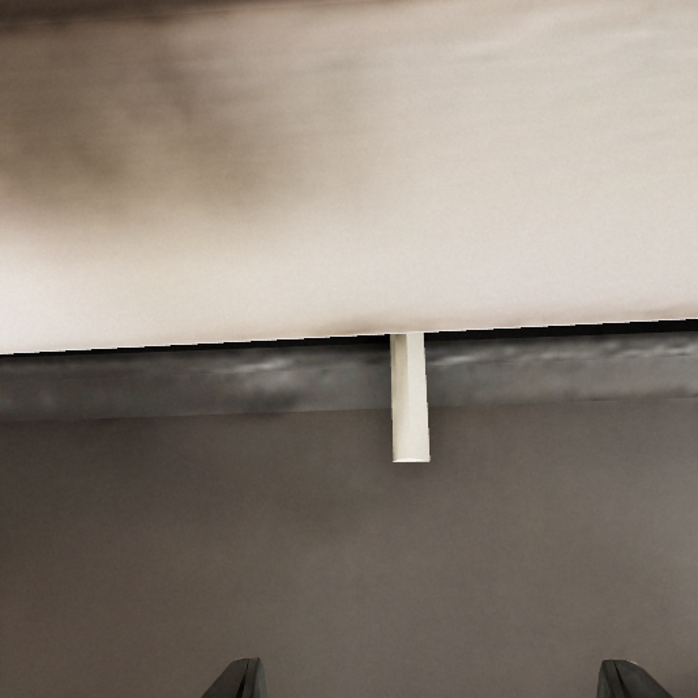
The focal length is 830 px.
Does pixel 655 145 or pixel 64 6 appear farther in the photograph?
pixel 655 145

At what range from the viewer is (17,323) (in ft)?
0.572

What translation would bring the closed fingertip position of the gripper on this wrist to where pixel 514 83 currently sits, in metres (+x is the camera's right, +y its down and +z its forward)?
(0.016, -0.080, 0.031)

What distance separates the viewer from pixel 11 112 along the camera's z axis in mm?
126

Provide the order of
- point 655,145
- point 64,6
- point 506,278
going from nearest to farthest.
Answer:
1. point 64,6
2. point 655,145
3. point 506,278

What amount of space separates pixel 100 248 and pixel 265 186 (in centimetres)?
3.6

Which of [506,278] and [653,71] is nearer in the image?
[653,71]

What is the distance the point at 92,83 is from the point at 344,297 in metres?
0.066

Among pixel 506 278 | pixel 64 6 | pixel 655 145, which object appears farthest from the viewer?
pixel 506 278

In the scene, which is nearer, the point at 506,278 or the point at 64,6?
the point at 64,6

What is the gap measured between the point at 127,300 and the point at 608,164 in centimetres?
9.5

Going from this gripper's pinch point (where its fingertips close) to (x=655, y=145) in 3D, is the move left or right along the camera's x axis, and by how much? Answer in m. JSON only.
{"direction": "right", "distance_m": 0.041}

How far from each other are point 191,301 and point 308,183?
4.2 centimetres

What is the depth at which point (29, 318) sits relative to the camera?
0.173 m

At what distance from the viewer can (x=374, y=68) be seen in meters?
0.120

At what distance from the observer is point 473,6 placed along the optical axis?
11.2 cm

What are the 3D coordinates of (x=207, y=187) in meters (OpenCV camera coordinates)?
(-0.024, -0.027, 0.141)

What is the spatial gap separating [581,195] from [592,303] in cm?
3.4

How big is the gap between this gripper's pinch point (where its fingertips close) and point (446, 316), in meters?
0.096

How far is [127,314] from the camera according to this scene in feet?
0.565

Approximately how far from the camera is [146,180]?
13.9 cm

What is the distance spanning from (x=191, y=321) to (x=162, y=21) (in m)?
0.073

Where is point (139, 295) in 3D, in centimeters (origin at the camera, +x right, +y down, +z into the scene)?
(-4.2, -1.1, 16.7)

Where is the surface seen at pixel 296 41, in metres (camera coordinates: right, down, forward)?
(-0.007, -0.043, 0.116)

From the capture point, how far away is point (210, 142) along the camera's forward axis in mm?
132

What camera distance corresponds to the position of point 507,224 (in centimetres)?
15.0
